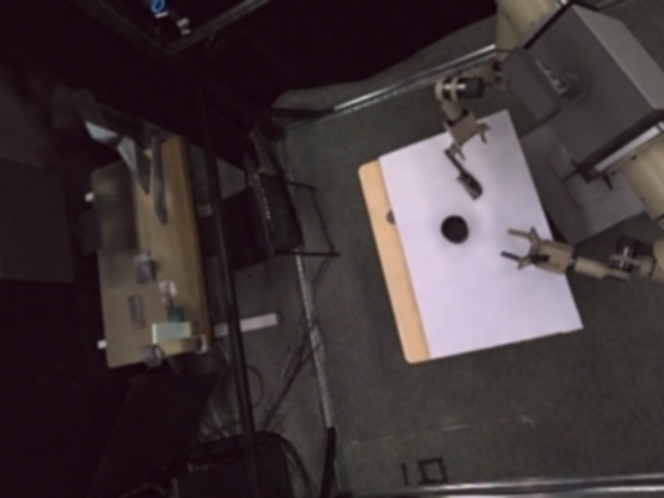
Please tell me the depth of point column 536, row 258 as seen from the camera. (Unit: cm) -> 128
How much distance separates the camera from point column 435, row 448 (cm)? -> 214
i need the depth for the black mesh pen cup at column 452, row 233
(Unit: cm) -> 161
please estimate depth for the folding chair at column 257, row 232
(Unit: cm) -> 219
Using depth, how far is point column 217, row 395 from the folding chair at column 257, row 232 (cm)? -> 110
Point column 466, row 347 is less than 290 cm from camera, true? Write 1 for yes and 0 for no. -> 1
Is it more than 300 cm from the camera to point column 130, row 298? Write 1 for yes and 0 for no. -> 0
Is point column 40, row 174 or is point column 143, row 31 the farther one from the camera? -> point column 40, row 174
